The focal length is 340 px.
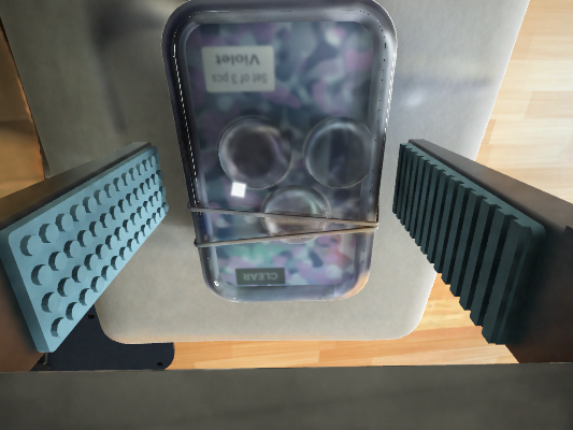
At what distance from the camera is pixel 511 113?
0.856 metres

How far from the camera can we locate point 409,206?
94mm

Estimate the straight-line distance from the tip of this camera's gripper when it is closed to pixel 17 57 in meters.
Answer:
0.110

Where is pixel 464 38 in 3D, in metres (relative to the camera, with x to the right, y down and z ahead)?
(0.065, -0.064, 0.123)

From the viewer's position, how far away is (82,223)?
6.6cm

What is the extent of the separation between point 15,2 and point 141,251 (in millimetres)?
106

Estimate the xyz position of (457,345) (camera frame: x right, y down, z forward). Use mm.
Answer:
(655, 500, 1299)

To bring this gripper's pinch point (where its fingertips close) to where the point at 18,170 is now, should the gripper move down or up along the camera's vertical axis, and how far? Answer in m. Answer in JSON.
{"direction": "up", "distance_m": 0.021}

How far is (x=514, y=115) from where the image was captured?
0.860m

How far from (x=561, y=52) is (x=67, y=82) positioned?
104.1 cm

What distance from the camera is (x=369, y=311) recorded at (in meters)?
0.189

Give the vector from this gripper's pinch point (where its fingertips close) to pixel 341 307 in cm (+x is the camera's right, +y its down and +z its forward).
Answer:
(3.2, 6.5, 7.5)

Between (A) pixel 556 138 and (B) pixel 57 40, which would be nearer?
(B) pixel 57 40

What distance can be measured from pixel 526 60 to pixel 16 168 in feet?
3.246

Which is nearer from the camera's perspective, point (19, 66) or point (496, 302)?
point (496, 302)

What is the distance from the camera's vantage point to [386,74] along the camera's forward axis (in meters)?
0.085

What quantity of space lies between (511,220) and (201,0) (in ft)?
0.252

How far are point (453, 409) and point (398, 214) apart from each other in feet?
0.284

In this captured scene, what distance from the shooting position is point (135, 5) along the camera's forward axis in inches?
4.68

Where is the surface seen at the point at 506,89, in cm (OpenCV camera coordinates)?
(53.7, -30.4, 82.4)

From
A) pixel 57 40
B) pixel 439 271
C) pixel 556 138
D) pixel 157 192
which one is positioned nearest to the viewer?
pixel 439 271

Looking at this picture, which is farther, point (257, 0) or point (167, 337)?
point (167, 337)

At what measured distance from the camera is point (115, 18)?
12.1cm

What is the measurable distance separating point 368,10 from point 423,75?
0.201 ft

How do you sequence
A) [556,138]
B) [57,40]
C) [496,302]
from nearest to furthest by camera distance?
[496,302] → [57,40] → [556,138]

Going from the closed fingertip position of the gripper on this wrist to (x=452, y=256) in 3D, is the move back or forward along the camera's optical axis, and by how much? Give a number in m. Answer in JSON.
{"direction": "back", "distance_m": 0.043}

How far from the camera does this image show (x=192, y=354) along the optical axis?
1.153 m
